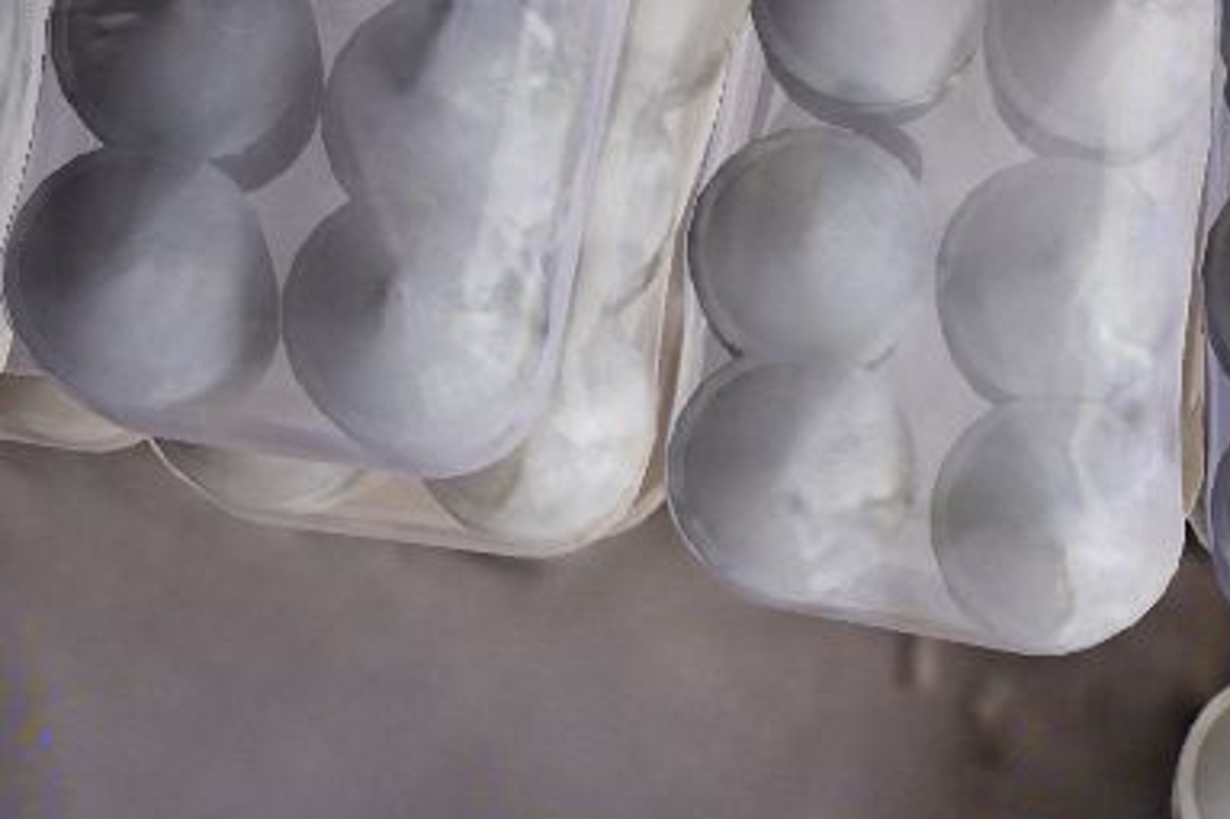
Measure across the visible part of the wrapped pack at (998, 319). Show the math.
True span ≈ 7.5 cm
Edges: (684, 299), (1184, 331)
Span in pixels = √((1184 − 684)² + (331 − 299)²) = 501 px
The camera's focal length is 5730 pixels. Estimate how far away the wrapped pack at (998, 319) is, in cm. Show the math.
Distance from the camera = focal length × true span / span in pixels = 5730 × 7.5 / 501 = 85.8 cm
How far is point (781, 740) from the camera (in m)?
0.926
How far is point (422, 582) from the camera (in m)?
0.929
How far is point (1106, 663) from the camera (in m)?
0.927
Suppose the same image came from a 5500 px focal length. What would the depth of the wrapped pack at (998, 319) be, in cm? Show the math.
Distance from the camera = focal length × true span / span in pixels = 5500 × 7.5 / 501 = 82.3 cm
